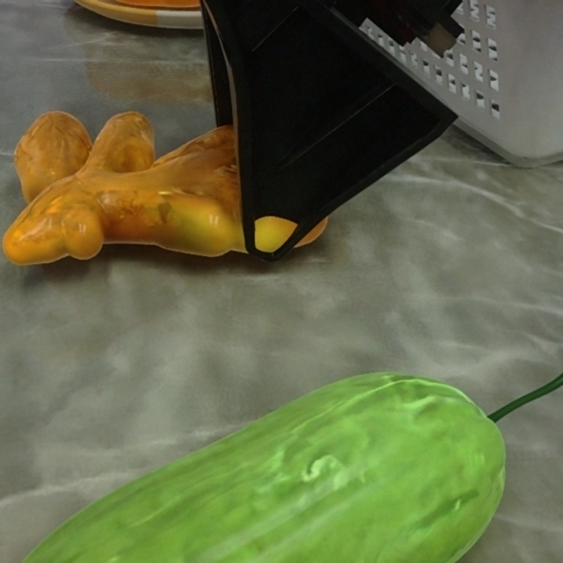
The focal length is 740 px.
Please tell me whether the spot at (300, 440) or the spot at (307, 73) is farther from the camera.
spot at (307, 73)
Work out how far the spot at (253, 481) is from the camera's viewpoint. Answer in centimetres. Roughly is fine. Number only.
14
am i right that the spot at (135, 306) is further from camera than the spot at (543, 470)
yes
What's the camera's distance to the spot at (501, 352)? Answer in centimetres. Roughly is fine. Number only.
23
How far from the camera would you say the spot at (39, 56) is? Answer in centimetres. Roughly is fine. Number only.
43
